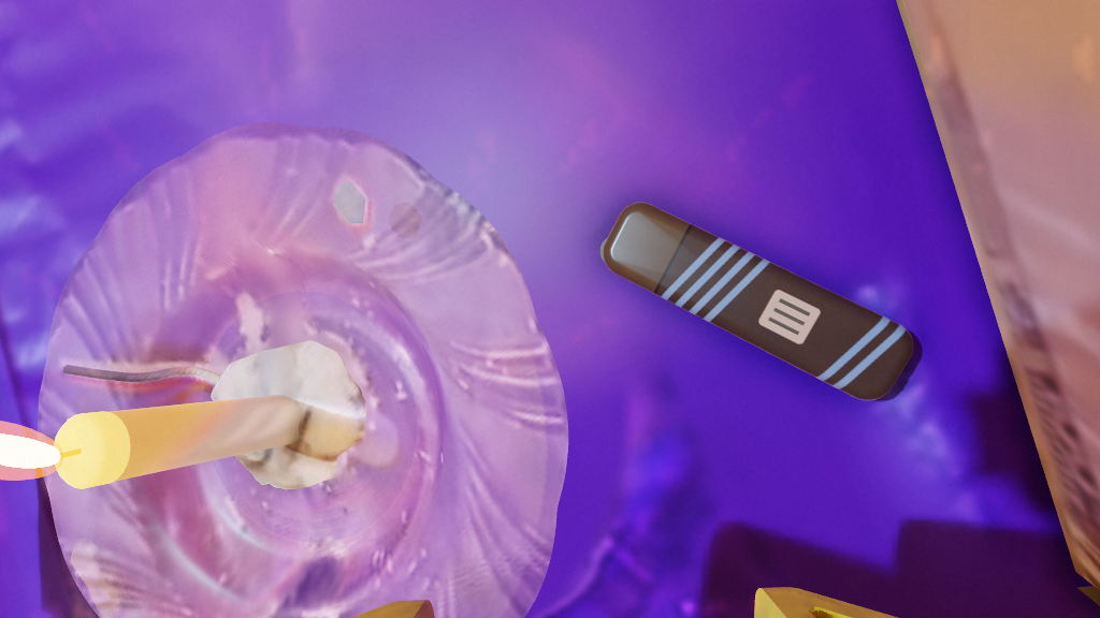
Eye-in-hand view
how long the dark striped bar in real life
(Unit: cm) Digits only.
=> 8.0
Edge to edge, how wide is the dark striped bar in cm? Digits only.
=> 2.1
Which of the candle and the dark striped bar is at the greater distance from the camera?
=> candle
